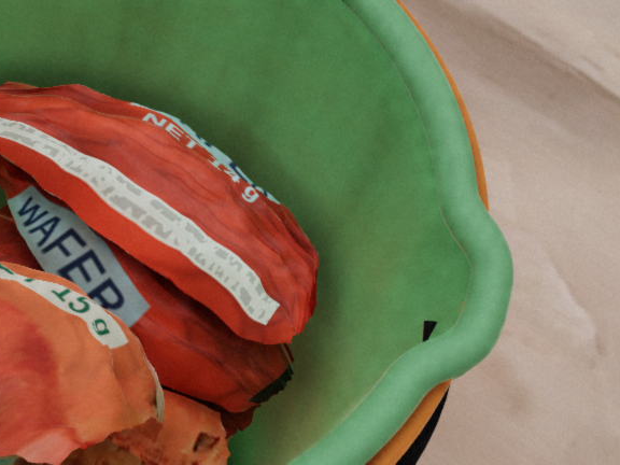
So how far away from us is the red candy at column 89, row 161 in this picture? Answer: 35.1 centimeters.
How far is the spot at pixel column 344, row 230 from where the picture was taken? Answer: 35.4 centimeters.
Work out how far the red candy at column 89, row 161 is from the spot at pixel column 513, row 112. Answer: 19.7 centimeters.
I need to know if the spot at pixel column 610, row 252 is closer than 30 centimeters to the camera. True or false? Answer: False.
How far is the spot at pixel column 491, row 389 from me, looking through this camera? Answer: 45.4 centimeters.
I need the depth offset of the spot at pixel column 513, row 112 relative to the spot at pixel column 156, row 84, please. Answer: 13.2 centimeters.
Is the spot at pixel column 9, row 332 out past 50 centimeters from the camera? True or false? Answer: False.
Estimate depth: the spot at pixel column 482, row 382. Answer: 45.5 centimeters.
